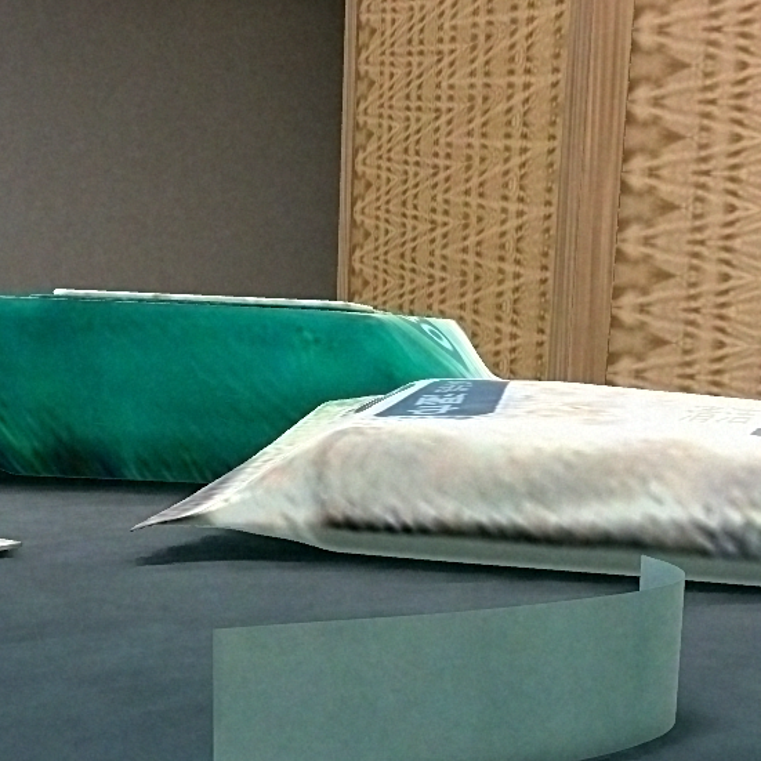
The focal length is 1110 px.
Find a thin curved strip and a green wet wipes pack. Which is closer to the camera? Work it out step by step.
Thin curved strip: pixel (386, 695), depth ≈ 11.4 cm
Green wet wipes pack: pixel (91, 399), depth ≈ 32.3 cm
Comparison: 11.4 < 32.3
Closer to the camera: thin curved strip
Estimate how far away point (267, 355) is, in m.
0.311
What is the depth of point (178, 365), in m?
0.315
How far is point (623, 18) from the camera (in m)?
0.881
